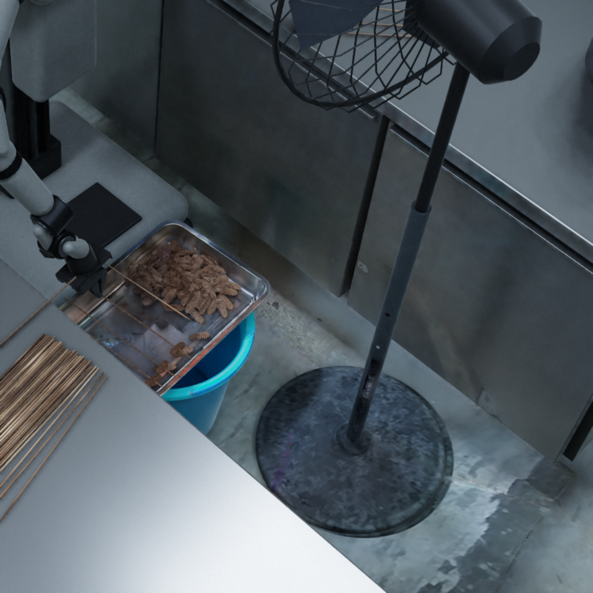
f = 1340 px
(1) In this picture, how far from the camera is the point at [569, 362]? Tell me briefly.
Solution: Roughly 2.63 m from the viewpoint.
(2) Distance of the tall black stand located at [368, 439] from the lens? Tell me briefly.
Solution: 2.97 m.
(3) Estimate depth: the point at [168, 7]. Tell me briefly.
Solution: Close to 2.86 m.
